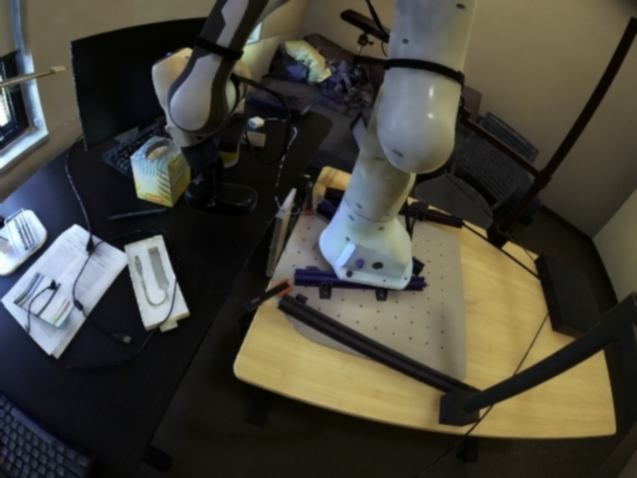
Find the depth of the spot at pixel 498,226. The camera is 0.872m from the spot at pixel 498,226.
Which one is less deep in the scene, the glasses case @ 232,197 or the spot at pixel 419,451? The glasses case @ 232,197.
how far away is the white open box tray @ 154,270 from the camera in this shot Roughly 0.566m from the viewpoint.
